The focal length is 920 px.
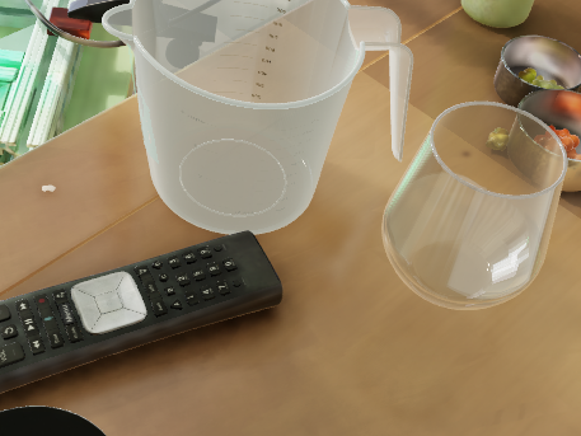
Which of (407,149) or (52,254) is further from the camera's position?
(407,149)

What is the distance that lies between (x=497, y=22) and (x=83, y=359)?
1.431ft

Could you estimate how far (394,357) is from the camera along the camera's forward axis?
1.706 feet

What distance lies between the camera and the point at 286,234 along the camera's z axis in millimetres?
570

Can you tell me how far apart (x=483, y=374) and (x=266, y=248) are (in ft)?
0.477

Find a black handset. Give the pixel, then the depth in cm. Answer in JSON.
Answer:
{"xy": [60, 329], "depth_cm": 47.3}

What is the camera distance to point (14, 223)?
1.801 ft

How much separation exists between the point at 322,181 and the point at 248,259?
4.22 inches

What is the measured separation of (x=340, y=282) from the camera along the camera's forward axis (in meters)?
0.550

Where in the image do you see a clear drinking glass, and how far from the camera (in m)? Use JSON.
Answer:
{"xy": [498, 237], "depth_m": 0.477}

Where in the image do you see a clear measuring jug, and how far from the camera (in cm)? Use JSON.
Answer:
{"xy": [263, 137], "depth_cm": 48.4}

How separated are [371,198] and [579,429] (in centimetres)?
18.7

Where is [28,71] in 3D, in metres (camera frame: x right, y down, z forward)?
(-0.212, -0.118, 0.735)

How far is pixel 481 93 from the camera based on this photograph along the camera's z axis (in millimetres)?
684

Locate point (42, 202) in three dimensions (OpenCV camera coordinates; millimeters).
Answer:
(-154, -9, 562)

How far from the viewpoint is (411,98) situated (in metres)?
0.671

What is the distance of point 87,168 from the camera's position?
586mm

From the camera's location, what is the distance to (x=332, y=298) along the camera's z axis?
542 mm
